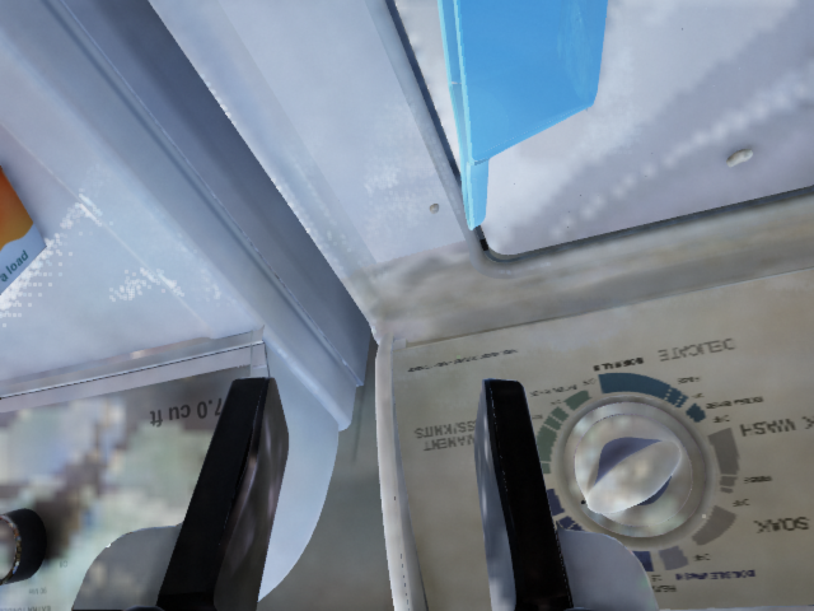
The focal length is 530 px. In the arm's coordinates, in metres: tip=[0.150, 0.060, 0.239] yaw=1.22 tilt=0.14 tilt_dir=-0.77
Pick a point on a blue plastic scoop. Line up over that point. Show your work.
Blue plastic scoop: at (497, 50)
Where the gripper would land: (417, 41)
Error right in the image ≈ 0.026 m
Error up in the image ≈ 0.022 m
Image right, in the arm's axes = (cos(yaw), sin(yaw)) = (cos(1.22), sin(1.22)) = (0.344, 0.939)
Image up, in the arm's axes = (-sin(yaw), cos(yaw)) = (-0.939, 0.344)
Move = error right × image right + error up × image up = 0.026 × (0.344, 0.939) + 0.022 × (-0.939, 0.344) = (-0.012, 0.032) m
Target = tip + move = (0.150, 0.060) + (-0.012, 0.032) = (0.138, 0.092) m
Distance to move = √((-0.012)² + 0.032²) = 0.034 m
Lined up already (within 0.02 m)? 0.034 ≥ 0.02, so no
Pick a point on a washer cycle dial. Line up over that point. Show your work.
Washer cycle dial: at (662, 483)
Where the gripper would land: (417, 41)
Error right in the image ≈ 0.111 m
Error up in the image ≈ -0.133 m
Image right, in the arm's axes = (cos(yaw), sin(yaw)) = (cos(1.22), sin(1.22)) = (0.344, 0.939)
Image up, in the arm's axes = (-sin(yaw), cos(yaw)) = (-0.939, 0.344)
Move = error right × image right + error up × image up = 0.111 × (0.344, 0.939) + (-0.133) × (-0.939, 0.344) = (0.163, 0.058) m
Target = tip + move = (0.150, 0.060) + (0.163, 0.058) = (0.313, 0.118) m
Distance to move = √(0.163² + 0.058²) = 0.173 m
Lined up already (within 0.02 m)? 0.173 ≥ 0.02, so no
